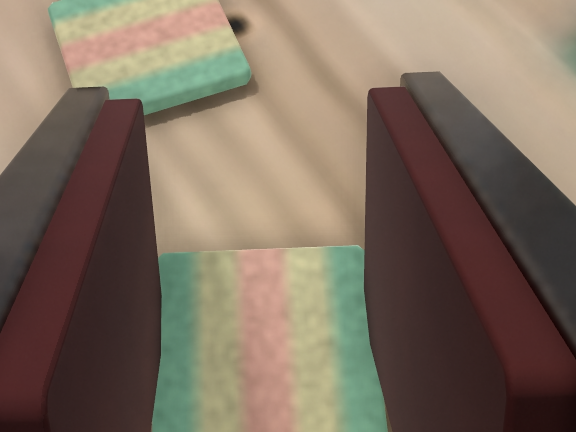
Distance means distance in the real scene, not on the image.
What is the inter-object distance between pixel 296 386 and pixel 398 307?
1.8cm

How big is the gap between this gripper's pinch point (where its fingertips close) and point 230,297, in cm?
0.9

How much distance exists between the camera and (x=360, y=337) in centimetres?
7.8

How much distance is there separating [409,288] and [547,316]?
18 millimetres

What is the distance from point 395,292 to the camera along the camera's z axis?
0.06 meters

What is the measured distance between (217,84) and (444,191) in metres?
0.06

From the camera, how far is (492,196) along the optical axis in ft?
0.16

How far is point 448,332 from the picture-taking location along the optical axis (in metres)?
0.05

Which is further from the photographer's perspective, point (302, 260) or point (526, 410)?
point (302, 260)

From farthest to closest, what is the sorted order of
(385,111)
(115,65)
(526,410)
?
(115,65), (385,111), (526,410)

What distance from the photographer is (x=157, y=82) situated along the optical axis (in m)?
0.10

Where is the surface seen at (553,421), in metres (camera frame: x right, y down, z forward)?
(0.011, 0.009, 0.036)

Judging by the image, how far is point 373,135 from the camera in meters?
0.07

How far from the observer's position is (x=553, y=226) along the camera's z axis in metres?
0.05

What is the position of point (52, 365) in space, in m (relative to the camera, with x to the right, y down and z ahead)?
(-0.010, 0.006, 0.036)

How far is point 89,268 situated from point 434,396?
2.1 centimetres

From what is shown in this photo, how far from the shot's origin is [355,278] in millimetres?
81

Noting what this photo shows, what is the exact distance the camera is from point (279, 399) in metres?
0.07

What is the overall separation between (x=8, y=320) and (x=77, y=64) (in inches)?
2.78

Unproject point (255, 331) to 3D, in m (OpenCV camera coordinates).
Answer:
(-0.003, 0.011, 0.078)

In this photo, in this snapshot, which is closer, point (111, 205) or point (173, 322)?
point (111, 205)

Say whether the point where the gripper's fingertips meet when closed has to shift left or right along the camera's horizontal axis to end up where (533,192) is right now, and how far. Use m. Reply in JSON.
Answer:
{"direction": "right", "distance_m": 0.017}

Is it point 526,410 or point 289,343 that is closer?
point 526,410

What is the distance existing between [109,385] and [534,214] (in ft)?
0.09

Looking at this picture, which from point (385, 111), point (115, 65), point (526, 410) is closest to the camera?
point (526, 410)

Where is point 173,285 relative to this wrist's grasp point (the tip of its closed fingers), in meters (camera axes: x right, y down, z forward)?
(-0.008, 0.007, 0.003)

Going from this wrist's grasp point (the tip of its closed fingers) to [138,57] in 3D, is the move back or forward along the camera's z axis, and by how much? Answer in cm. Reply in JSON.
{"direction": "forward", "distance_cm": 2.9}
